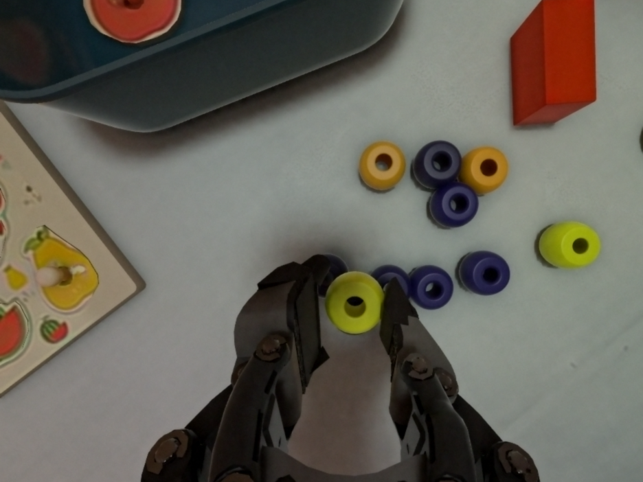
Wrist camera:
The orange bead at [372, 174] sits 73 mm from the gripper's fingertips.
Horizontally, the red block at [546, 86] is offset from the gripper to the right.
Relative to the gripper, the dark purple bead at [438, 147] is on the right.
